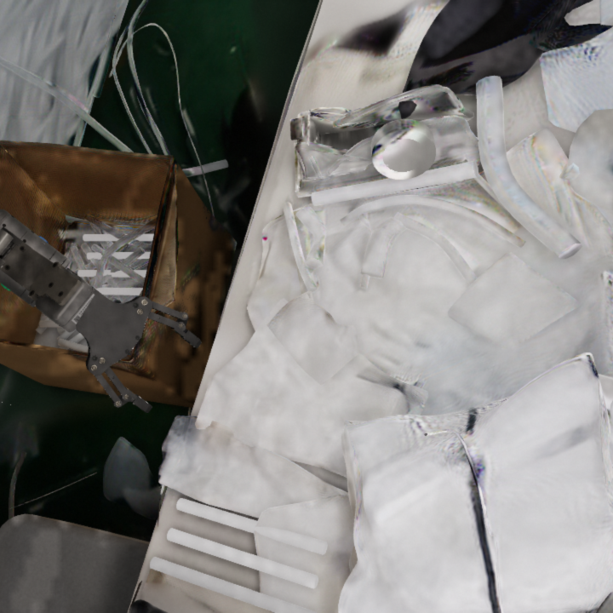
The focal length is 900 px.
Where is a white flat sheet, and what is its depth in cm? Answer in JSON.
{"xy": [190, 456], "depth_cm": 112.1}
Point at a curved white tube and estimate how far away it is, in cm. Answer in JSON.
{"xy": [489, 102], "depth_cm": 108.8}
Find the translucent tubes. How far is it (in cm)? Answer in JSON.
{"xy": [131, 265], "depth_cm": 186.6}
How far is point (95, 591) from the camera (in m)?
1.550
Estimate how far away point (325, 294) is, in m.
1.081
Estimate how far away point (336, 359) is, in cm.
104.5
